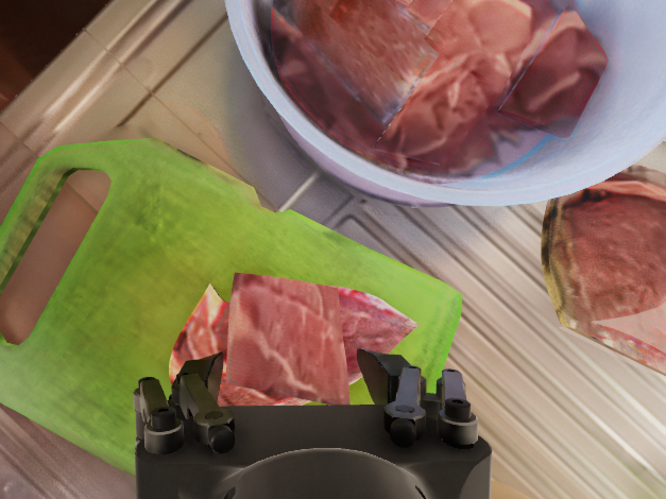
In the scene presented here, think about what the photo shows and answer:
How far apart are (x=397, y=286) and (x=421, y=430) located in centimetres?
17.5

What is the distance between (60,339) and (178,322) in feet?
0.252

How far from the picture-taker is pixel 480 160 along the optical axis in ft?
0.958

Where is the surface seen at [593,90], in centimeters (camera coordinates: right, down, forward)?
(14.5, -9.0, 28.5)

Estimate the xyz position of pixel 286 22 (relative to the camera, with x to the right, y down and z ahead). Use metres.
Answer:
(-0.032, -0.141, 0.280)

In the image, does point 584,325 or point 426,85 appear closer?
point 426,85

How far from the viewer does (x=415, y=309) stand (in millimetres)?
295

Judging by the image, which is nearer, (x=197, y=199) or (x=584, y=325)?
(x=197, y=199)

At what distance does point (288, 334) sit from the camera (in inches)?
10.33

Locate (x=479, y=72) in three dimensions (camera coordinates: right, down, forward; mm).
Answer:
(78, -97, 266)

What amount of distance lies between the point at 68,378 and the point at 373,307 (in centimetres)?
19.8

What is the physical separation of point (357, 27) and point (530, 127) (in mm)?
124

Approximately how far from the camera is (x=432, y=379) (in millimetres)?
293

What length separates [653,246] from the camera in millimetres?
292

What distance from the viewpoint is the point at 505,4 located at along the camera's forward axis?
0.870ft

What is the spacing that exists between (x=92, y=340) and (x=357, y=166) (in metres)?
0.197

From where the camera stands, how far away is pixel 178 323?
10.69 inches

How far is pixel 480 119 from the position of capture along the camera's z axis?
0.294 metres

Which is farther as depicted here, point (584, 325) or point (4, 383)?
point (584, 325)

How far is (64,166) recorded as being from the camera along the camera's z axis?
268 millimetres

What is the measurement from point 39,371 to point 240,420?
0.207 meters
